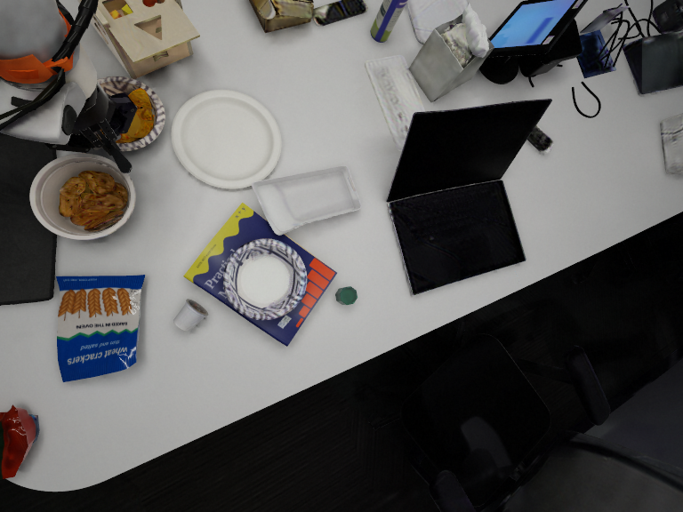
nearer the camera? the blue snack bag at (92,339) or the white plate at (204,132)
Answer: In the comparison between the blue snack bag at (92,339) and the white plate at (204,132), the closer to the camera is the blue snack bag.
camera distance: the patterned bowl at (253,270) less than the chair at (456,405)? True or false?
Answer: True.
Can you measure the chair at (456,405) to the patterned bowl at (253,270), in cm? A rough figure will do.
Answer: Straight-line distance, the chair at (456,405) to the patterned bowl at (253,270): 87 cm.
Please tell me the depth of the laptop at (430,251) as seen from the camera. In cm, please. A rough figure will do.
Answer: The range from the camera to the laptop at (430,251) is 78 cm.
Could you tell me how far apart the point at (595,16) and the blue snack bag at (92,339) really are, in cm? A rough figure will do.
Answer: In the real scene, the point at (595,16) and the blue snack bag at (92,339) are separated by 169 cm, point to point.
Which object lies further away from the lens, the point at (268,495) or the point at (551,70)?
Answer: Measured from the camera, the farther of the point at (268,495) and the point at (551,70) is the point at (268,495).
